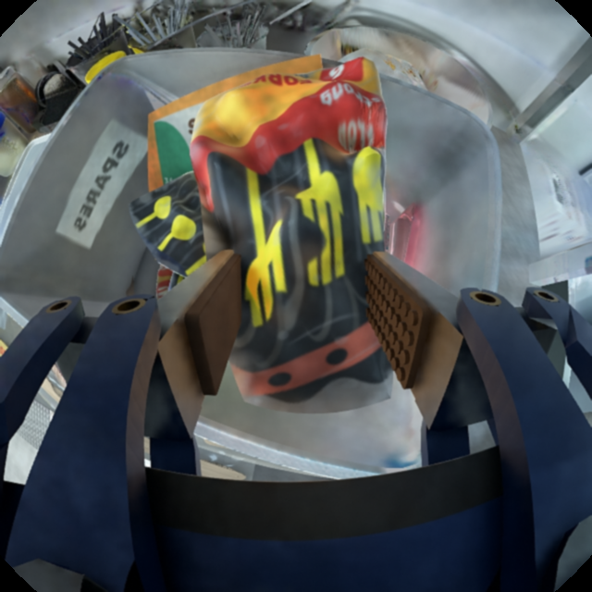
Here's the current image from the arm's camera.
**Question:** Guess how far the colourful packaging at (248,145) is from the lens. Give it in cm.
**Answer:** 8.6 cm

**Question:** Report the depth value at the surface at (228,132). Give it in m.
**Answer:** 0.091 m

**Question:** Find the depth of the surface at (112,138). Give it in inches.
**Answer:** 6.8 in

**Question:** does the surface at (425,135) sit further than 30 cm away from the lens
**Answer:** nope

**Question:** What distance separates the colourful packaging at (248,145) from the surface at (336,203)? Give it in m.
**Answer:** 0.040 m

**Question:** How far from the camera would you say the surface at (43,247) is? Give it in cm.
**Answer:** 14.4 cm

